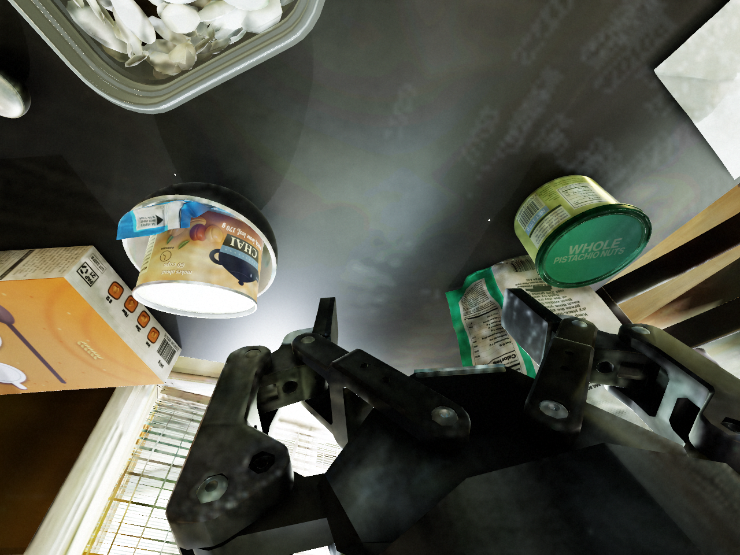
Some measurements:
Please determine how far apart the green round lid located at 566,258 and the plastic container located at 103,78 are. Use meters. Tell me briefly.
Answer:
0.345 m or so.
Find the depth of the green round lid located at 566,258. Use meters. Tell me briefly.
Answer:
Approximately 0.275 m.
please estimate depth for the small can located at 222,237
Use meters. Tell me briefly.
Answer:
I'd estimate 0.232 m.
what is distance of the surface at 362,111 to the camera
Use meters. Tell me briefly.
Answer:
0.244 m, roughly.
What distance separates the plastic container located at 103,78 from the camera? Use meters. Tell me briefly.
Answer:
0.168 m or so.
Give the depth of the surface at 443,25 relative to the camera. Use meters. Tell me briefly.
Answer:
That's 0.209 m.
